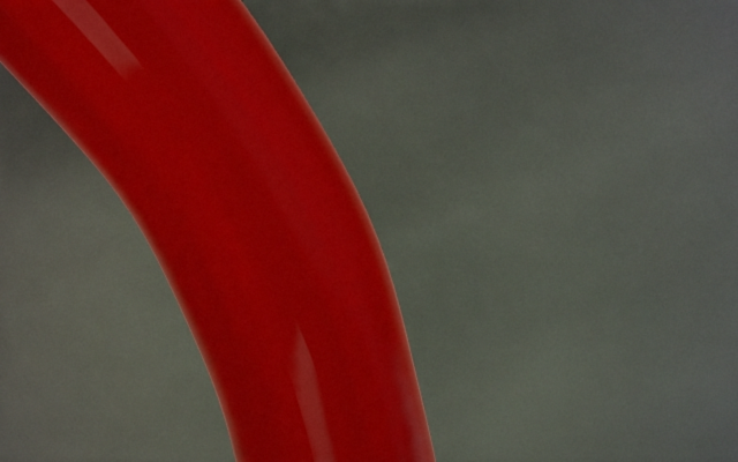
Question: Check the photo: how much farther is the surface at <446, 53> than the surface at <125, 118>? Measure in mm. Digits only.
Answer: 122

Question: Depth estimate for the surface at <120, 342>, please. Measure in mm. Digits only.
Answer: 170

Question: I need to know: is the surface at <125, 345> over 72 mm from the camera?
Answer: yes

